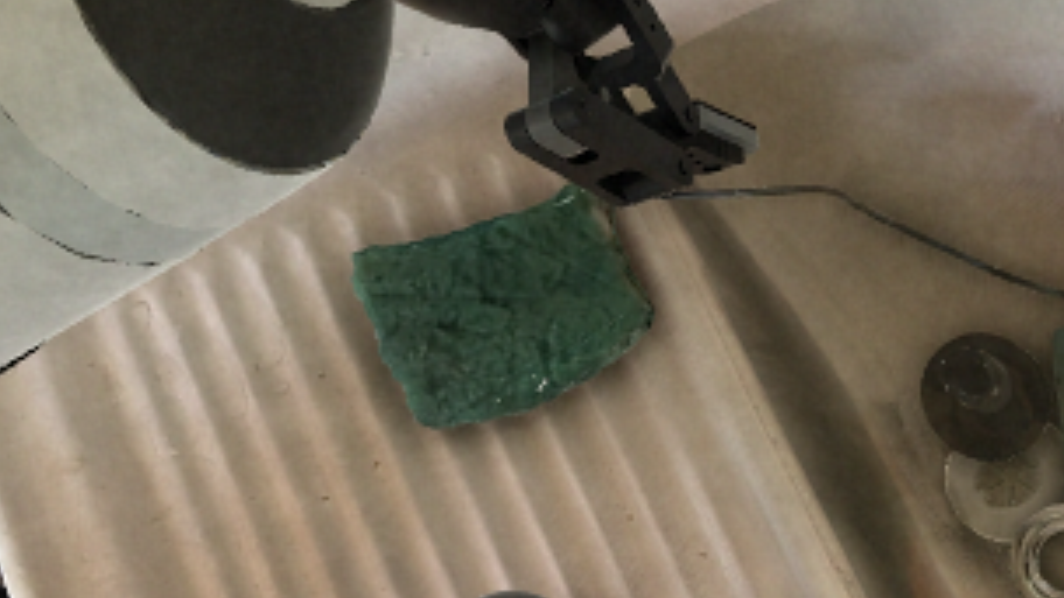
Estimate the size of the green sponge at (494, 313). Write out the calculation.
Real size ≈ 10.5 cm
Endpoints: (378, 350), (632, 271)
Size in pixels = √((632 - 378)² + (350 - 271)²) = 266 px
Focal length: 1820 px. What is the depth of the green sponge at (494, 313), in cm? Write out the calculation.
Distance = focal length × real size / size in pixels = 1820 × 10.5 / 266 = 71.8 cm
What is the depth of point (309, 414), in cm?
72.9
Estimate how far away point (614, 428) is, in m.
0.717
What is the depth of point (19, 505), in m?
0.723
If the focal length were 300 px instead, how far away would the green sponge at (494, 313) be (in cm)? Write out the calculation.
Distance = focal length × real size / size in pixels = 300 × 10.5 / 266 = 11.8 cm
